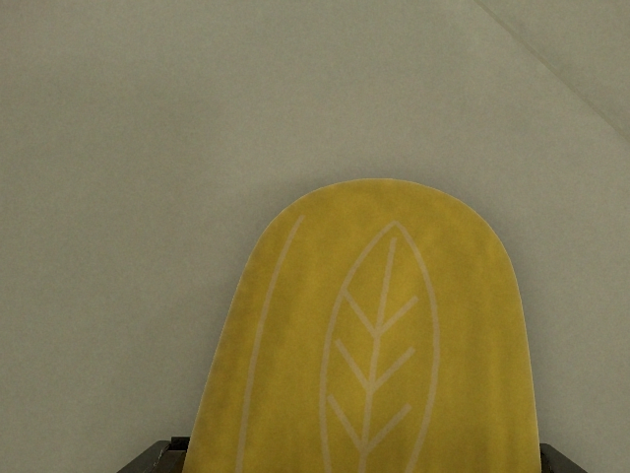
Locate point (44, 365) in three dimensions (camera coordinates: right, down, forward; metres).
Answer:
(-0.054, 0.026, 0.131)

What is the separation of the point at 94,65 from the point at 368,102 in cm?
6.4

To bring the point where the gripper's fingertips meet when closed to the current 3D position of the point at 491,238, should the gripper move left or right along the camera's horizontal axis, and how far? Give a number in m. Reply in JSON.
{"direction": "right", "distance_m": 0.020}

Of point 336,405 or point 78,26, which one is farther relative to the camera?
point 78,26

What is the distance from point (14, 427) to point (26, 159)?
5.7 centimetres

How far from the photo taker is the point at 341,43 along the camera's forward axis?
5.56 inches

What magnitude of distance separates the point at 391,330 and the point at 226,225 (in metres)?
0.06

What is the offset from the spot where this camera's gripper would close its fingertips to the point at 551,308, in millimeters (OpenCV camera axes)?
(38, -22, 25)

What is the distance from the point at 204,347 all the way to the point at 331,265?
5.0 centimetres

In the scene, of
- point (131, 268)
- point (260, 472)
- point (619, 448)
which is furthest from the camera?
point (131, 268)

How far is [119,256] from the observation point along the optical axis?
0.14 meters

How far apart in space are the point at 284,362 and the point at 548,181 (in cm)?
7.2

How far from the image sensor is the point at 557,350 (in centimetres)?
11.7

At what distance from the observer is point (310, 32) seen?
5.64 inches

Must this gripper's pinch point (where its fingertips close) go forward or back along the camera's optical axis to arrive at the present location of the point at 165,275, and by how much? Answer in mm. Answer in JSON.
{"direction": "forward", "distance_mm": 38}

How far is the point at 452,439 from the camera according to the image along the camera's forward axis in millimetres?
74

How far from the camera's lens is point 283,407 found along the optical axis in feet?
0.25

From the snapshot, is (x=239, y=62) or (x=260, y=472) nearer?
(x=260, y=472)

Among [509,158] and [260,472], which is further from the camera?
[509,158]

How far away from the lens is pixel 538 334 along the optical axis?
4.66 inches

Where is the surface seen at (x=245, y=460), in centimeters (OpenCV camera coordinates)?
(-0.8, 2.6, 7.5)

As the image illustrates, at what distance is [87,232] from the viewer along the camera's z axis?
0.14m

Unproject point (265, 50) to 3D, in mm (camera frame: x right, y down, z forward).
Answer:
(-11, -41, 144)

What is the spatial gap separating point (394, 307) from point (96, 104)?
9.5 centimetres

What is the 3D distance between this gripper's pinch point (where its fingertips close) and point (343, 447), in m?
0.02

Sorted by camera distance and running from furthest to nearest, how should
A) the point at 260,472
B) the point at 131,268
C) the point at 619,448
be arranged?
the point at 131,268 → the point at 619,448 → the point at 260,472

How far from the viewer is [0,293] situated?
0.14 metres
